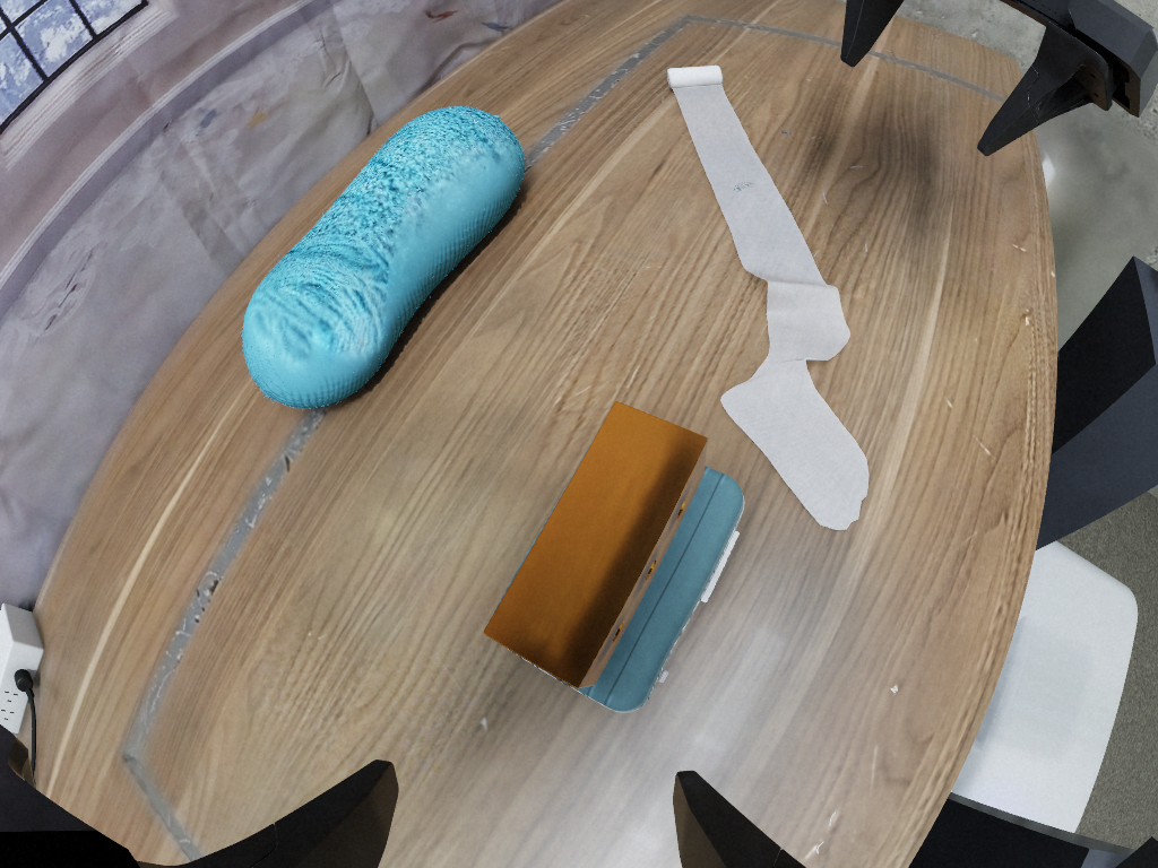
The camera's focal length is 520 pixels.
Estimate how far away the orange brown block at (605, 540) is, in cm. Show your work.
Real size ≈ 10.3 cm
Edge pixels: (534, 665), (673, 423)
Size in the image = sqrt((673 - 534)^2 + (665 - 423)^2) = 279 px
Depth = focal length * real size / size in the image = 520 * 10.3 / 279 = 19.2 cm
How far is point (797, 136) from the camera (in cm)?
38.9
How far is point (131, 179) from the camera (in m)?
0.31
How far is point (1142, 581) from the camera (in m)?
0.76
